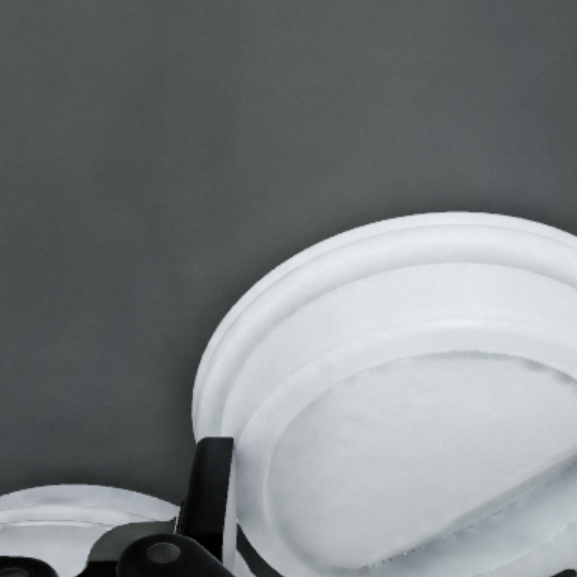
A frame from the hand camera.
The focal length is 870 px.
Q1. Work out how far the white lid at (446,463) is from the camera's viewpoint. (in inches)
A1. 6 inches.

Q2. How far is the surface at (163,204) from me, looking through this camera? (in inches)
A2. 6 inches.

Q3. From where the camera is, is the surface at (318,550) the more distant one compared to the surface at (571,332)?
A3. Yes.

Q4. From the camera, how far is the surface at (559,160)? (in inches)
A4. 6 inches.

